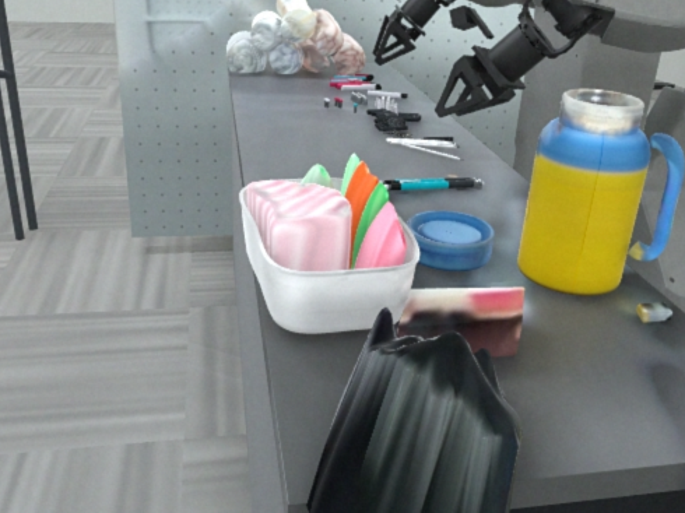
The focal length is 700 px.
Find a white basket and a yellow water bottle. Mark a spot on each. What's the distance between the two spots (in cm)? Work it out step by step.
White basket: pixel (351, 308), depth ~ 56.7 cm
Yellow water bottle: pixel (603, 178), depth ~ 62.0 cm
Offset in the image plane ~ 24.9 cm
Depth offset = 62.0 - 56.7 = 5.3 cm
Distance = sqrt(offset in the image plane**2 + depth offset**2) = sqrt(24.9**2 + 5.3**2) = 25.5 cm
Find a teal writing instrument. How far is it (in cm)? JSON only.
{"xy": [400, 186], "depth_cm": 89.9}
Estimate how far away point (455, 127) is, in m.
1.208
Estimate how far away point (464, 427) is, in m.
0.424
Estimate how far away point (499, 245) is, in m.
0.770
